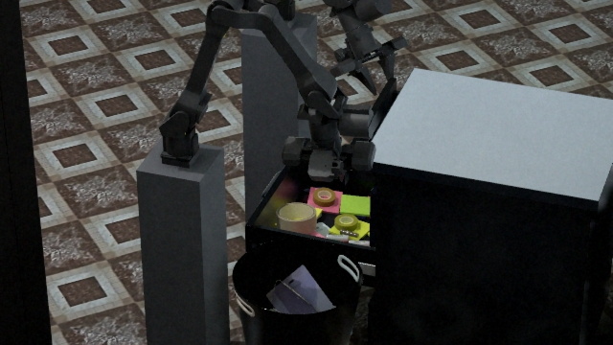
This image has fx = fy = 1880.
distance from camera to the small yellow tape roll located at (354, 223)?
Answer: 4.26m
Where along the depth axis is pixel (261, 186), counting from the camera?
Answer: 4.57m
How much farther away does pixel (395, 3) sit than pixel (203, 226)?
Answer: 1.78m
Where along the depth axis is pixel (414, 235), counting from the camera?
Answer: 3.96m
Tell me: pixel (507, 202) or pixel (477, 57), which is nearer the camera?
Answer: pixel (507, 202)
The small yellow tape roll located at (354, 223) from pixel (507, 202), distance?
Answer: 0.52m
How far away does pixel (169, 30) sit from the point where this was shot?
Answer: 5.53m
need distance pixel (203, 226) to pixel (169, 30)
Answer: 1.72m
